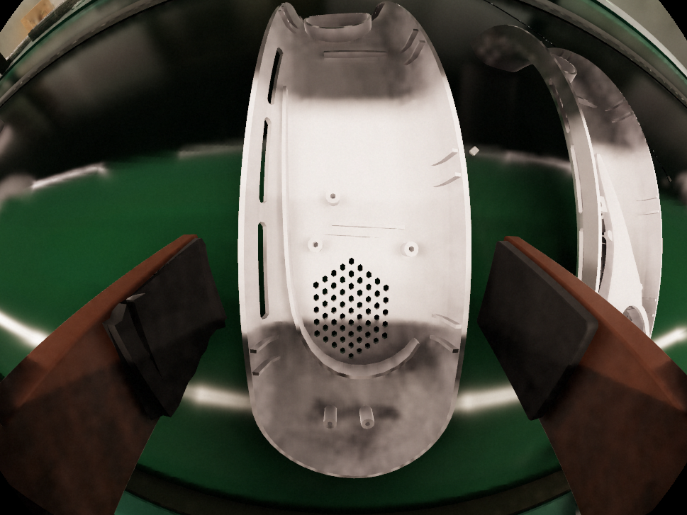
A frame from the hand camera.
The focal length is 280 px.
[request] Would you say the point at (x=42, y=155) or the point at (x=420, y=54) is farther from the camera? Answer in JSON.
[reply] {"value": "point at (x=42, y=155)"}
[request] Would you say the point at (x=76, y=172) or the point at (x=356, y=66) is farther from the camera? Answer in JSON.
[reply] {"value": "point at (x=76, y=172)"}
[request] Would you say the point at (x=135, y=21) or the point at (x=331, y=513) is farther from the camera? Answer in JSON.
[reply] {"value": "point at (x=135, y=21)"}
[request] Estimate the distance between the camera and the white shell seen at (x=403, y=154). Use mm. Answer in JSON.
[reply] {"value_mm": 76}
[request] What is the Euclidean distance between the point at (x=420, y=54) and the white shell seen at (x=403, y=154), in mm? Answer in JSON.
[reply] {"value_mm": 33}
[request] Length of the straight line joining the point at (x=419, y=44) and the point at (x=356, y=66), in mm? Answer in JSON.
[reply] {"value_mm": 24}
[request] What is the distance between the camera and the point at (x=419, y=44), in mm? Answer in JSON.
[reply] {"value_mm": 63}
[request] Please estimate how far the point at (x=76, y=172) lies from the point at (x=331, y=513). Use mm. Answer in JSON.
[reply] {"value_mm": 222}
